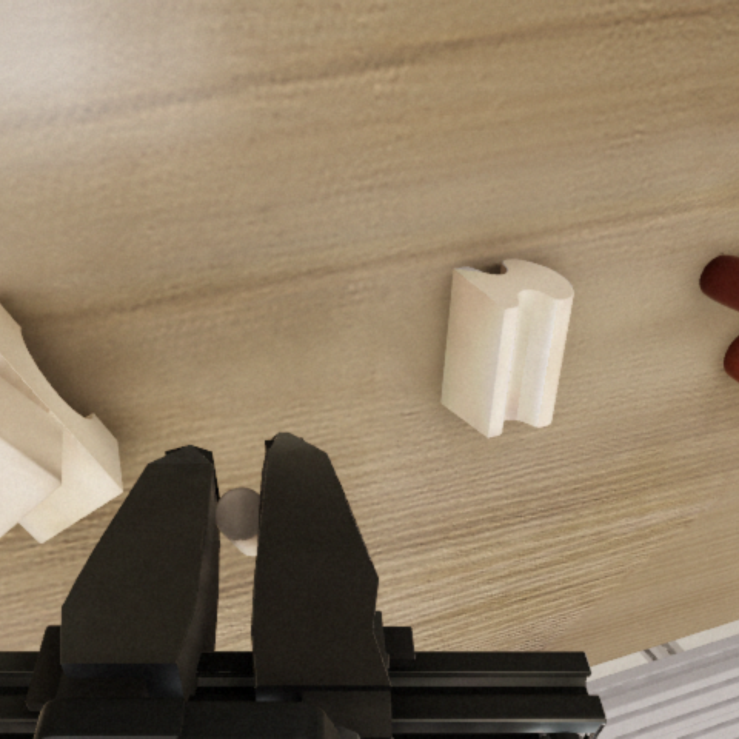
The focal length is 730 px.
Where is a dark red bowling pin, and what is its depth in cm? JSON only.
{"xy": [719, 279], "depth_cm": 26.9}
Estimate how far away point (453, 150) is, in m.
0.23
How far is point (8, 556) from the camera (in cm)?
25.0
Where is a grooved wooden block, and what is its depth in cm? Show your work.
Pixel: (519, 367)
Edge pixels: (498, 435), (515, 259)
Apparent size = √((515 - 498)² + (435 - 259)²) = 177 px
True size ≈ 6.1 cm
Distance = focal length · true size / apparent size = 730 · 6.1 / 177 = 25.2 cm
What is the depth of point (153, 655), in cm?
8.9
